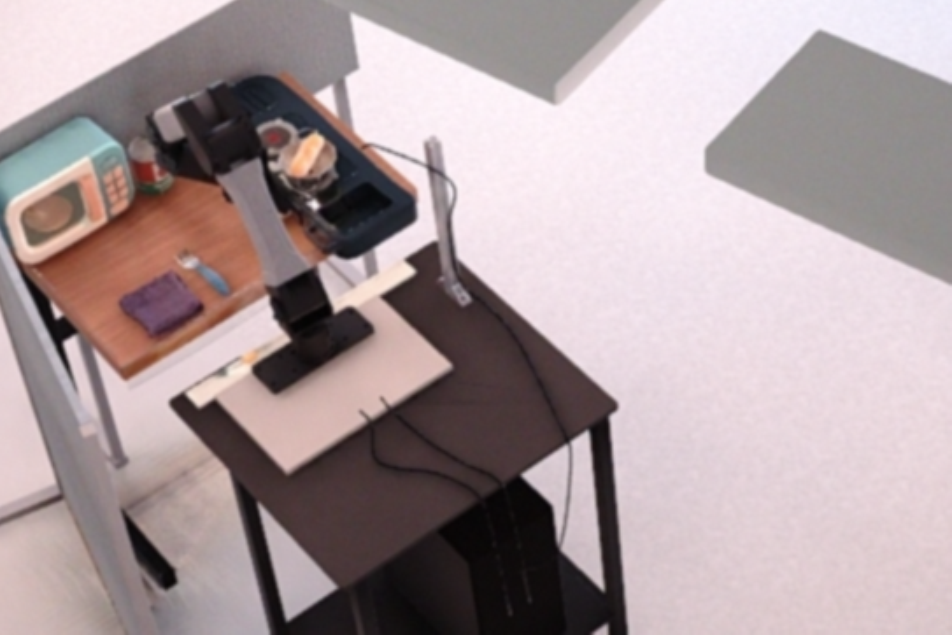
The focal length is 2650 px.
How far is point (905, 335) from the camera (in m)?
5.035
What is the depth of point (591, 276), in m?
5.234
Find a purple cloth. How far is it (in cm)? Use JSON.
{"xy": [179, 304], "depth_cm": 429.9}
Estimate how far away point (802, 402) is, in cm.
495.1
